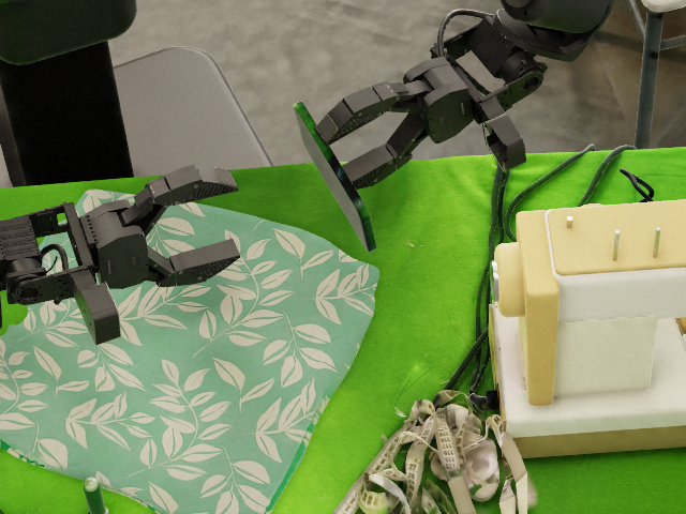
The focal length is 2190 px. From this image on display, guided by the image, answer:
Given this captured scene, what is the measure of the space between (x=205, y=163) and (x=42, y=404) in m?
0.832

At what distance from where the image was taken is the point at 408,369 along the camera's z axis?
8.084ft

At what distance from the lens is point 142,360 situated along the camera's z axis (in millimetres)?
2483

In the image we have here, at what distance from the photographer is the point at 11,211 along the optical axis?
103.37 inches

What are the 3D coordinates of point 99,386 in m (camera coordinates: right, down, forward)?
(-0.274, 0.145, 2.465)

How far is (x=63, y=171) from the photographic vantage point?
2992mm

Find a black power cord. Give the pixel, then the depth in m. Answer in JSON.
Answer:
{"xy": [496, 184], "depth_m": 2.609}

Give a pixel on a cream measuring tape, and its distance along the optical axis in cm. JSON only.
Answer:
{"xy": [452, 433], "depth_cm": 240.0}

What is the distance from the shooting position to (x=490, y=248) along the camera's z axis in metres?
2.554

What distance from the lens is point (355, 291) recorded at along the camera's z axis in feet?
8.291

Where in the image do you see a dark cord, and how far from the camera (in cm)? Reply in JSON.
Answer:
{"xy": [467, 357], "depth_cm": 245.6}

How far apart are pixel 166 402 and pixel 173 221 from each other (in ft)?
0.839

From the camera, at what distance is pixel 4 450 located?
7.946 ft

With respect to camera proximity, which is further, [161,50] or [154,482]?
[161,50]

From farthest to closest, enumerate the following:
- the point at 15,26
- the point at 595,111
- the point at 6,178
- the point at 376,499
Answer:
the point at 595,111, the point at 6,178, the point at 15,26, the point at 376,499

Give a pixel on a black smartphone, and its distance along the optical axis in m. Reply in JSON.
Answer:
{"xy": [361, 226], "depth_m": 2.366}

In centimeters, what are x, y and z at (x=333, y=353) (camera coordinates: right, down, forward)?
(-1.0, 10.9, 247.5)

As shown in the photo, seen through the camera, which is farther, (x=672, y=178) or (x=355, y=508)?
(x=672, y=178)

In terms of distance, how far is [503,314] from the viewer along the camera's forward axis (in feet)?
7.304

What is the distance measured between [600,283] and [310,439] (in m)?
0.415

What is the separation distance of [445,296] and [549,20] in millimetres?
339
